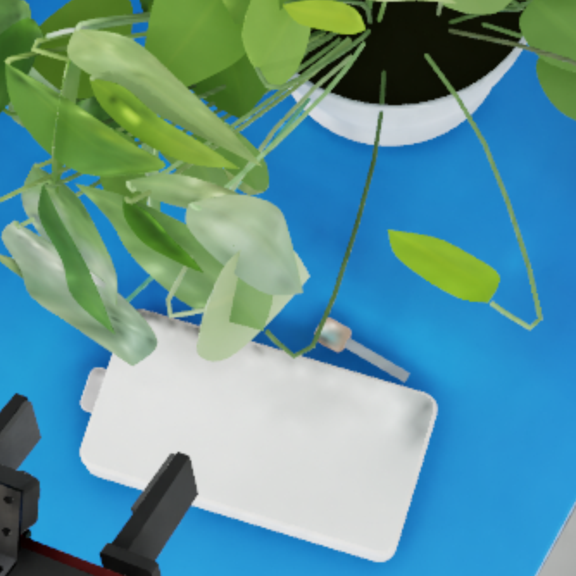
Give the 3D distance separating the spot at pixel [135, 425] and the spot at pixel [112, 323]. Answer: That's roughly 0.09 m.
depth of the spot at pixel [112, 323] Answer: 1.35 m.
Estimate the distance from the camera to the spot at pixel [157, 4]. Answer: It's 1.27 m away.
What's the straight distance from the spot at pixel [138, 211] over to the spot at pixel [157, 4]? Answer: They're about 0.10 m apart.
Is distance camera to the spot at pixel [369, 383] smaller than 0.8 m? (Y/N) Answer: N
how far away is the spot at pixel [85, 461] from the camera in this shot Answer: It's roughly 1.42 m from the lens.
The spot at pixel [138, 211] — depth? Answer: The camera is 1.27 m from the spot at pixel [138, 211].
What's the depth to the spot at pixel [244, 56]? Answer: I'd estimate 1.31 m.
